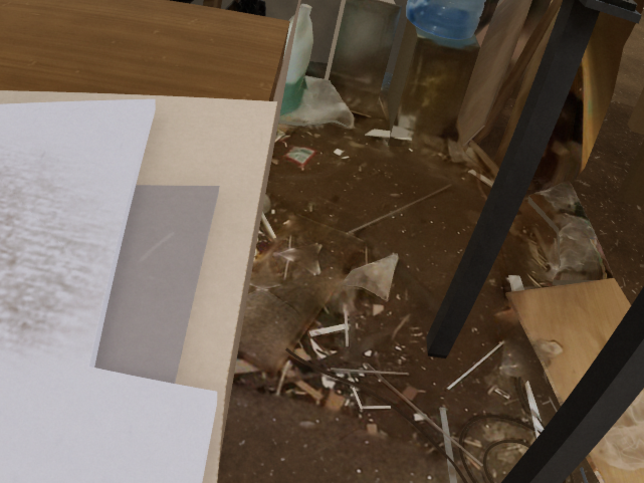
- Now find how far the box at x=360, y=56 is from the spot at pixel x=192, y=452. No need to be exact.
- ~73 inches
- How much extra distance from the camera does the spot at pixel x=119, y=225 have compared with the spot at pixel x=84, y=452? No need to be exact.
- ~2 inches
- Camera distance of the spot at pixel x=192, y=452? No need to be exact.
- ~5 inches
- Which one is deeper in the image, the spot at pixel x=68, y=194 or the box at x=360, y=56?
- the box at x=360, y=56
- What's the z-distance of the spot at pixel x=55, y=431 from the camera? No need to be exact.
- ~5 inches
